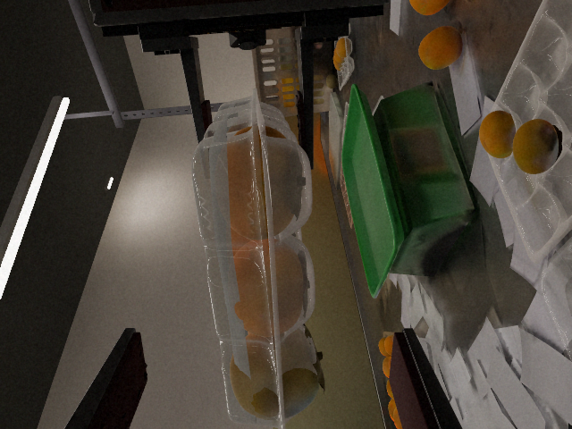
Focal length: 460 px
**Question:** What's the range from the camera to the persimmon seen at (305, 393)?
**Answer:** 22.8 cm

**Question:** What's the depth to the white paper seen at (459, 74)?
**Answer:** 60.8 cm

**Question:** Looking at this photo, would you say the spot at (352, 262) is nearer to the camera than the green tray seen at (379, 219)? (yes/no)
**Answer:** No

